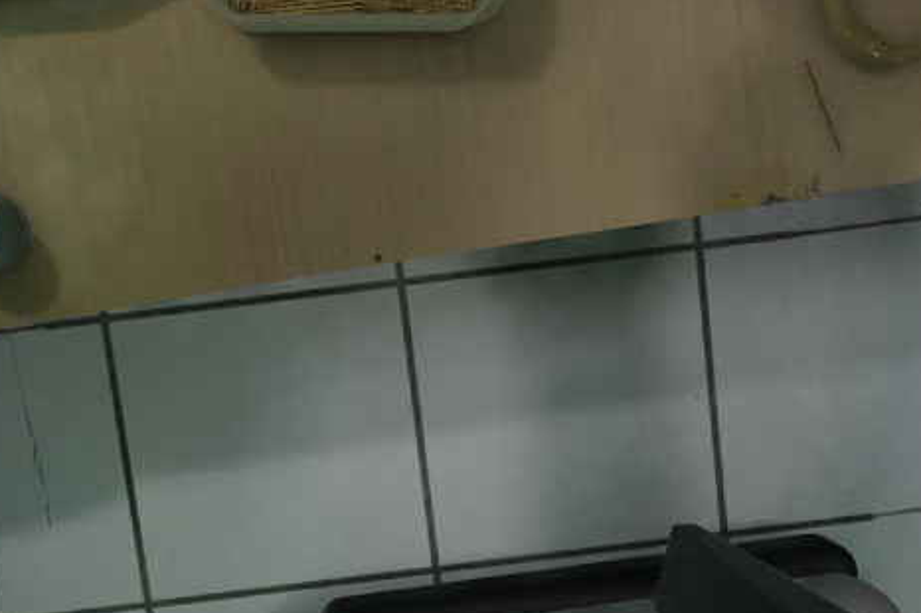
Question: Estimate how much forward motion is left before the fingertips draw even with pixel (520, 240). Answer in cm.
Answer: 41.6 centimetres from the fingertips.

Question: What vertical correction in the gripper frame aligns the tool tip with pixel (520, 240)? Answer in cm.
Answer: In the tool frame, the vertical correction needed to align with pixel (520, 240) is 11.9 centimetres down.

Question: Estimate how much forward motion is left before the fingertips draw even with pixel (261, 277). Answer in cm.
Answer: 40.7 centimetres from the fingertips.

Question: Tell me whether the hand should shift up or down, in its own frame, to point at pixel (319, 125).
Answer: In gripper coordinates, the vertical direction toward pixel (319, 125) is down.

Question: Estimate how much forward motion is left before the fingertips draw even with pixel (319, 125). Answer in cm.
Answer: 44.4 centimetres from the fingertips.

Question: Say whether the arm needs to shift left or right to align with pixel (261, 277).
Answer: Left, as far as I can tell.

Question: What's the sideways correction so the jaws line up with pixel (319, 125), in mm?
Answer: Close to 13 millimetres to the left.

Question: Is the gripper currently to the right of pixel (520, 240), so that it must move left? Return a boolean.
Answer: False

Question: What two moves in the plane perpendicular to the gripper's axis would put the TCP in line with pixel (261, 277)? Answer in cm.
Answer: Move the gripper 5.0 centimetres to the left and 14.0 centimetres down.

